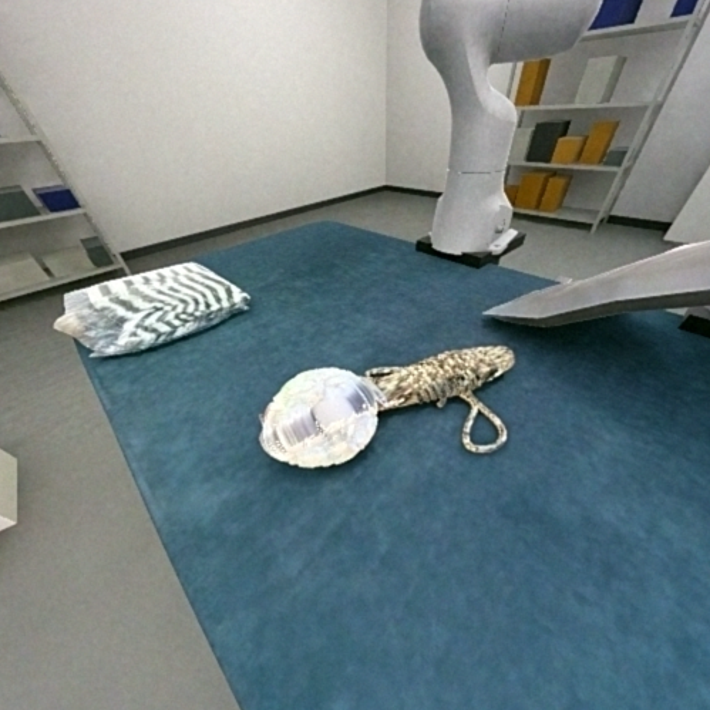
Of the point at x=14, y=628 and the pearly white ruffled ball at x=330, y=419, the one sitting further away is the point at x=14, y=628.
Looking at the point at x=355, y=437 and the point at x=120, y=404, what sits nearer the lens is the point at x=355, y=437.
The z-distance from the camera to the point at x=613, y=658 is 15 cm.
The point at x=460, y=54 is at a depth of 50 cm.
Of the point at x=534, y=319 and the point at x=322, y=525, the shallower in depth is the point at x=322, y=525.
